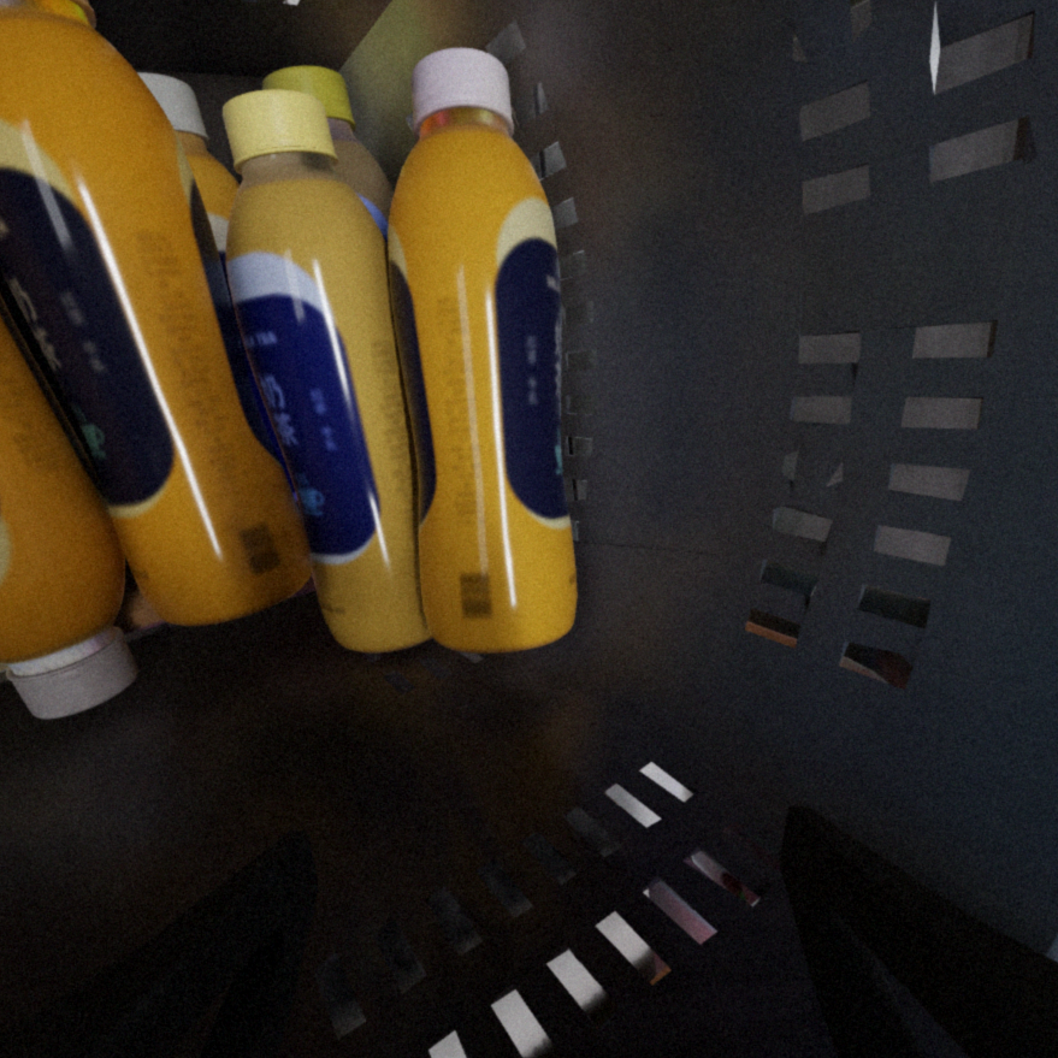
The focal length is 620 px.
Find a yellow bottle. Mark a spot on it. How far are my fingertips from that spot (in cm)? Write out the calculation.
Where the fingertips would meet: at (545, 845), depth ~ 10.9 cm
Yellow bottle: at (502, 430), depth ~ 23.2 cm
Forward = object depth - fingertip depth = 23.2 - 10.9 = 12.3 cm
Right of the fingertips ~ -1.3 cm
Down from the fingertips ~ -10.2 cm
Total distance = sqrt(forward**2 + right**2 + down**2) = sqrt(12.3**2 + (-1.3)**2 + (-10.2)**2) = 16.0 cm
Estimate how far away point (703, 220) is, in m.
0.214
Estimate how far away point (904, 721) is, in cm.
18.2
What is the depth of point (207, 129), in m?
0.296
